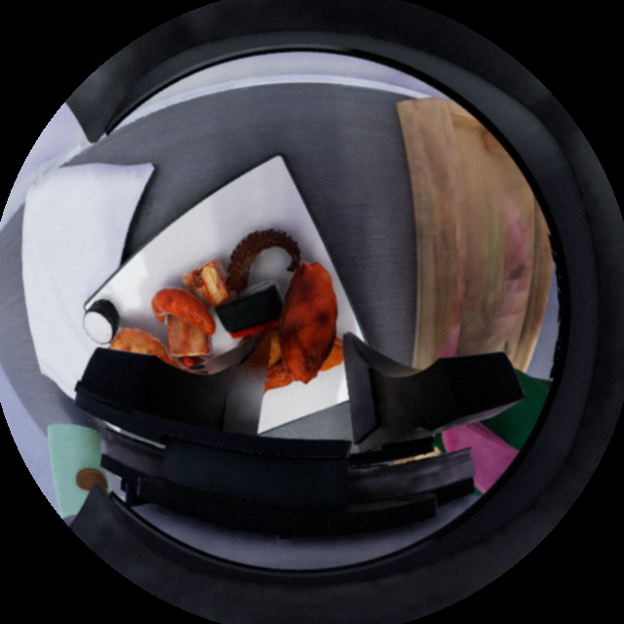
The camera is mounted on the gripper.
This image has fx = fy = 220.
> is the white rice sushi at <107, 319> nearer to camera compared to the spot at pixel <376, 310>
Reply YES or NO.
YES
> is the spot at pixel <403, 280> nearer to camera compared to the pork belly slice at <209, 275>
Reply YES or NO.
NO
> I want to know how far the spot at pixel <442, 138> is from the camera. Answer in mm.
~120 millimetres
> 300 millimetres: is the orange shrimp at <192, 307> farther than that from the camera? Reply YES or NO.
NO
